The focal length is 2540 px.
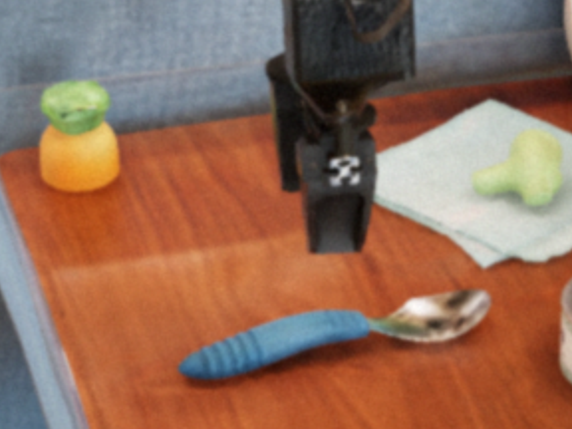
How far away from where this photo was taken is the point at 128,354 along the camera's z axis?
1.059 m

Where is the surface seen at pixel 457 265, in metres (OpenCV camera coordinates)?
(0.075, 0.022, 1.116)

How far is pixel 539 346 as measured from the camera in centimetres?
105.8

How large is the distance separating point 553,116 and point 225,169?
0.165m

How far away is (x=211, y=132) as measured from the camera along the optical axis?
123.0cm

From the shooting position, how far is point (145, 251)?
1132mm

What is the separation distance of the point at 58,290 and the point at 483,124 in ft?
0.784

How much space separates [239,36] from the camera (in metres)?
1.248

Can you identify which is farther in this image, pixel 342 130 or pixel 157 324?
pixel 157 324

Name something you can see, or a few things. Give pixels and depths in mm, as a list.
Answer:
- blue handled spoon [255,348]: 1039 mm

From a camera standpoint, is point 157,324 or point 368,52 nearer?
point 368,52

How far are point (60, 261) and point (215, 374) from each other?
125 mm

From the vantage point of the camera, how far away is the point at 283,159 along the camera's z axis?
1.023 meters

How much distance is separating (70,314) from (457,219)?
183 millimetres

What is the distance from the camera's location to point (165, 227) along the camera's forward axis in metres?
1.150

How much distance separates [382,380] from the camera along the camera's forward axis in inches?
40.87

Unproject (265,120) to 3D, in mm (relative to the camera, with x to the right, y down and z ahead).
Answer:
(-10, -46, 1239)
